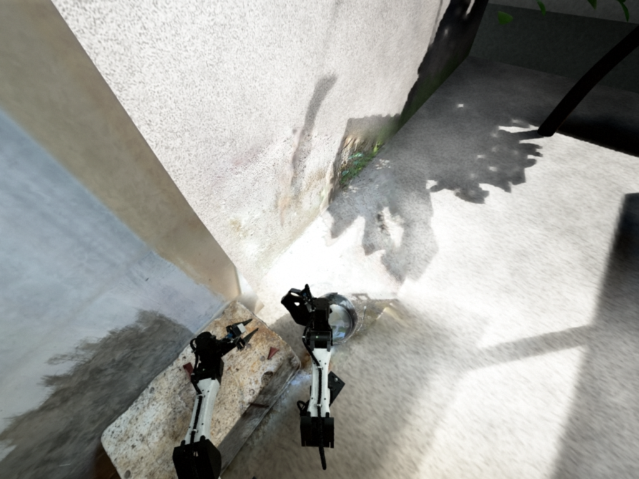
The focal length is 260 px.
[request] The spot at pixel <269, 120> — depth?
[reply] About 1.208 metres
[request] The spot at pixel <72, 242> nearer to the lens than the spot at pixel <286, 463>? Yes or no?
[reply] Yes
[request] Say which is nearer to the lens: the spot at pixel <441, 196> or the spot at pixel <241, 402>.
[reply] The spot at pixel <241, 402>
[request] Compared with the spot at pixel <17, 453>, is the spot at pixel <117, 448> farther from the camera? Yes or no?
[reply] Yes
